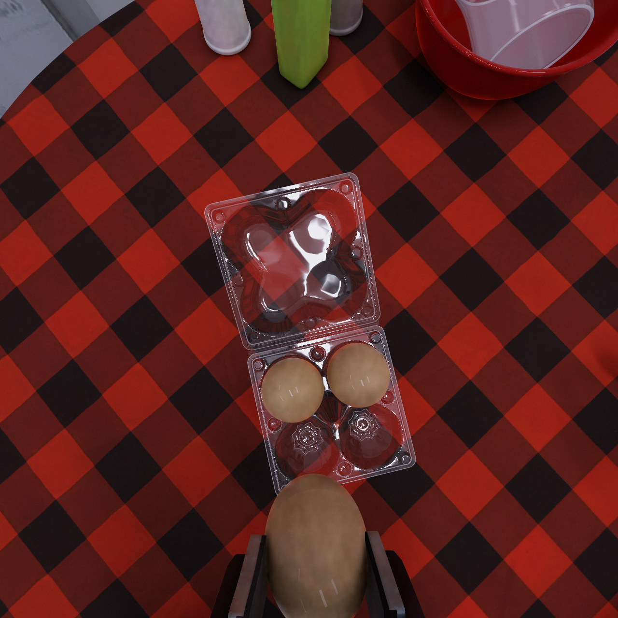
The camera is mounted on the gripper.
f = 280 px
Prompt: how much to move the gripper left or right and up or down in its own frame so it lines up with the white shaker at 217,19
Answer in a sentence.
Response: It's 3.1 in left and 13.6 in up in the gripper's frame.

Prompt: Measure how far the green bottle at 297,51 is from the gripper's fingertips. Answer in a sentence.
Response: It measures 12.7 in.

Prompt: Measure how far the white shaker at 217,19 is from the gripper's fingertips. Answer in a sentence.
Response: It measures 14.4 in.

